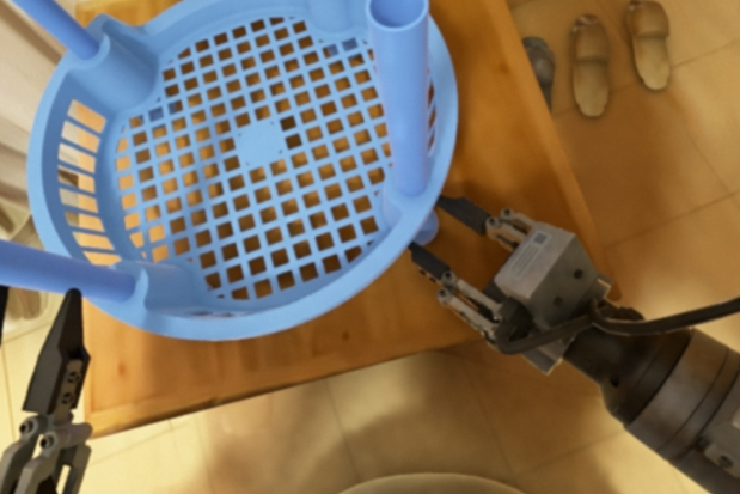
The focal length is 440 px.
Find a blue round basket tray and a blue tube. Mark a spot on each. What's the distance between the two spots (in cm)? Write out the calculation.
Blue round basket tray: at (114, 84), depth ≈ 38.8 cm
Blue tube: at (402, 12), depth ≈ 16.3 cm
Difference in the image plane ≈ 24.1 cm
Depth difference = 38.8 − 16.3 = 22.5 cm
Straight-line distance = √(difference in the image plane² + depth difference²) = √(24.1² + 22.5²) = 33.0 cm
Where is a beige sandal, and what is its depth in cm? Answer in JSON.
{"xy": [638, 13], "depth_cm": 95.7}
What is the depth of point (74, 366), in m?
0.227
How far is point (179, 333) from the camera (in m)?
0.289
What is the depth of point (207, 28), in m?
0.438
